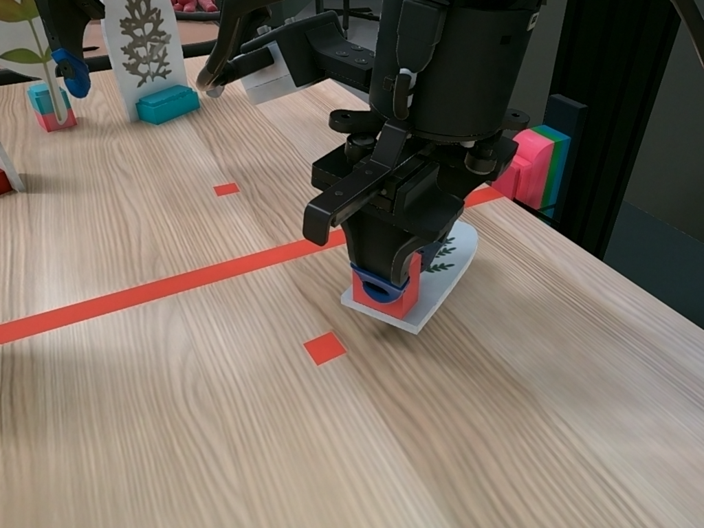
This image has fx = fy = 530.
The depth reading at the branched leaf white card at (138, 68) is 58.5 centimeters.
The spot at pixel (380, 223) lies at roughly 23.6 centimeters from the camera.
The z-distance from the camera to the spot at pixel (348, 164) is 22.5 centimeters.
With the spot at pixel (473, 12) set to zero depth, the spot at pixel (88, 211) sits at 27.2 centimeters.
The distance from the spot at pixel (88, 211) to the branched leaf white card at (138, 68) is 21.9 centimeters.
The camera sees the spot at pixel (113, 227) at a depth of 42.6 centimeters.
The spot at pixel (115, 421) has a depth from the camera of 27.7 centimeters.
